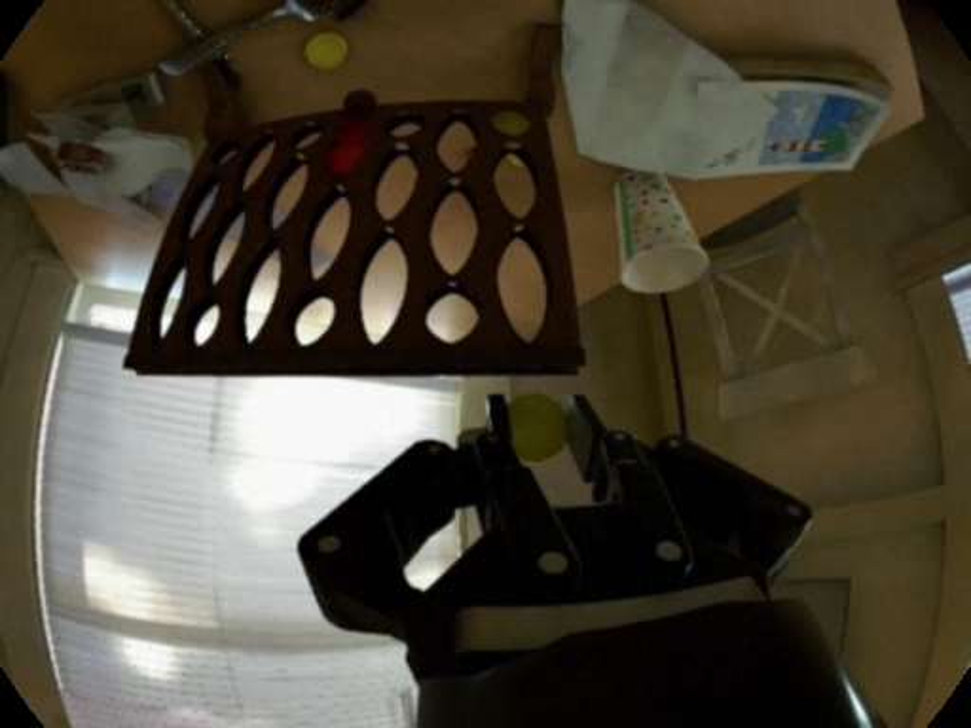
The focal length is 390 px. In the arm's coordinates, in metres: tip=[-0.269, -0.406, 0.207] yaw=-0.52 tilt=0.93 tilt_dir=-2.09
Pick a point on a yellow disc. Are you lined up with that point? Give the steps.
Yellow disc: pixel (520, 124)
Spot straight below the gripper: (506, 71)
Gap right in the image ≈ 0.005 m
Gap up in the image ≈ -0.001 m
Image right, in the arm's axes = (cos(yaw), sin(yaw)) = (cos(-0.52), sin(-0.52)) = (0.868, -0.497)
Image up, in the arm's axes = (-sin(yaw), cos(yaw)) = (0.497, 0.868)
Move = gap right · image right + gap up · image up = 0.005 · (0.868, -0.497) + (-0.001) · (0.497, 0.868) = (0.004, -0.003) m
Target = tip + move = (-0.269, -0.406) + (0.004, -0.003) = (-0.265, -0.409) m
Length of the move = √(0.004² + (-0.003)²) = 0.005 m
Lined up (within 0.02 m)? 0.005 < 0.02, so yes
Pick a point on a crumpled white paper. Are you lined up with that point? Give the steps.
Crumpled white paper: pixel (152, 162)
Spot straight below the gripper: (506, 71)
Gap right in the image ≈ -0.335 m
Gap up in the image ≈ -0.018 m
Image right, in the arm's axes = (cos(yaw), sin(yaw)) = (cos(-0.52), sin(-0.52)) = (0.868, -0.497)
Image up, in the arm's axes = (-sin(yaw), cos(yaw)) = (0.497, 0.868)
Move = gap right · image right + gap up · image up = -0.335 · (0.868, -0.497) + (-0.018) · (0.497, 0.868) = (-0.300, 0.151) m
Target = tip + move = (-0.269, -0.406) + (-0.300, 0.151) = (-0.569, -0.255) m
Length of the move = √((-0.300)² + 0.151²) = 0.336 m
Lined up (within 0.02 m)? 0.336 ≥ 0.02, so no
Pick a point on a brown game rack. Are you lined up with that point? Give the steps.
Brown game rack: pixel (549, 349)
Spot straight below the gripper: (506, 71)
Gap right in the image ≈ 0.008 m
Gap up in the image ≈ 0.004 m
Image right, in the arm's axes = (cos(yaw), sin(yaw)) = (cos(-0.52), sin(-0.52)) = (0.868, -0.497)
Image up, in the arm's axes = (-sin(yaw), cos(yaw)) = (0.497, 0.868)
Move = gap right · image right + gap up · image up = 0.008 · (0.868, -0.497) + 0.004 · (0.497, 0.868) = (0.009, -0.001) m
Target = tip + move = (-0.269, -0.406) + (0.009, -0.001) = (-0.260, -0.407) m
Length of the move = √(0.009² + (-0.001)²) = 0.009 m
Lined up (within 0.02 m)? 0.009 < 0.02, so yes
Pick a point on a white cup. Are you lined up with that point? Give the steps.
White cup: pixel (662, 268)
Spot straight below the gripper: (506, 71)
Gap right in the image ≈ 0.175 m
Gap up in the image ≈ -0.155 m
Image right, in the arm's axes = (cos(yaw), sin(yaw)) = (cos(-0.52), sin(-0.52)) = (0.868, -0.497)
Image up, in the arm's axes = (-sin(yaw), cos(yaw)) = (0.497, 0.868)
Move = gap right · image right + gap up · image up = 0.175 · (0.868, -0.497) + (-0.155) · (0.497, 0.868) = (0.075, -0.222) m
Target = tip + move = (-0.269, -0.406) + (0.075, -0.222) = (-0.194, -0.628) m
Length of the move = √(0.075² + (-0.222)²) = 0.234 m
Lined up (within 0.02 m)? 0.234 ≥ 0.02, so no
